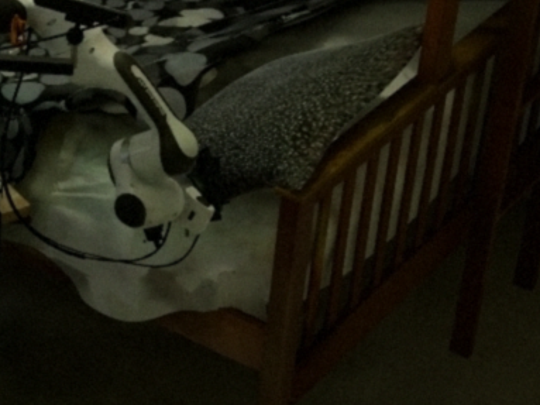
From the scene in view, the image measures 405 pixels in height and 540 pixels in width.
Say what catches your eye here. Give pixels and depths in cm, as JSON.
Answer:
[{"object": "black speckled pillow", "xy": [277, 119], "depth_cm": 404.0}]

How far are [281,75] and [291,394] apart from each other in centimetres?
68.4

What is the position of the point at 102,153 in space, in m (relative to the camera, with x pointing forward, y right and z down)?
(4.341, -0.365, -0.107)

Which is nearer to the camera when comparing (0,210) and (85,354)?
(0,210)

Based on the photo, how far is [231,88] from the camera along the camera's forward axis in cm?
431.5

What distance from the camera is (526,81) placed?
4.925m

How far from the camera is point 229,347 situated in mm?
4256

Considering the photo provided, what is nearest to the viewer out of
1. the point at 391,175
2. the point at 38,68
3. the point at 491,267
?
the point at 38,68

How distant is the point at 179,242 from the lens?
4.202 m

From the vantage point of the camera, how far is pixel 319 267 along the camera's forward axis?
4.203 metres

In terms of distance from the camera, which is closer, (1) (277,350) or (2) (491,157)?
(1) (277,350)

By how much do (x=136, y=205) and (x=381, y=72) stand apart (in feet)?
2.356

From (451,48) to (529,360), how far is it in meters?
0.985

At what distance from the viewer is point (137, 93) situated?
373.1 cm

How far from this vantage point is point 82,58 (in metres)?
3.718

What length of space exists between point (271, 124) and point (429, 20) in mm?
476

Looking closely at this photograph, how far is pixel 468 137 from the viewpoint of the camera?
15.457ft

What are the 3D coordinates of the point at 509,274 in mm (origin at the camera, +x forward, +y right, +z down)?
(5398, 643, 193)
